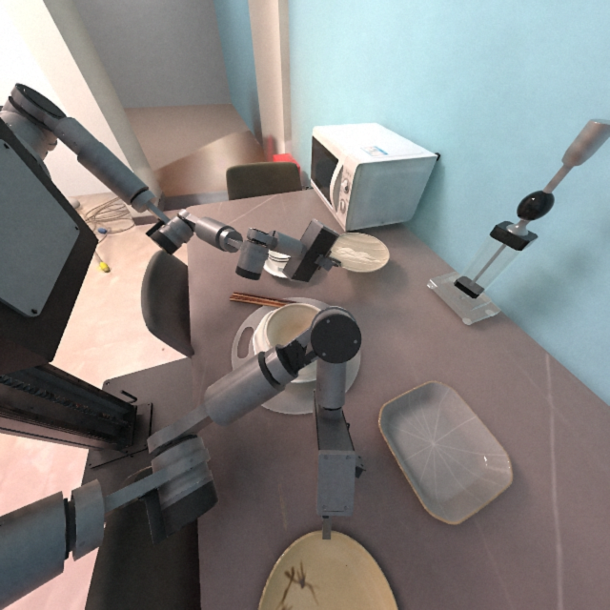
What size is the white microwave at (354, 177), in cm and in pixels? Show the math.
True span: about 53.3 cm
Endpoints: (310, 177), (428, 177)
Apparent span = 428 - 310 = 118 px
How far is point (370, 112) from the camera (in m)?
1.10
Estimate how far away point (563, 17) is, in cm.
46.8
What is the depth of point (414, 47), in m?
0.80
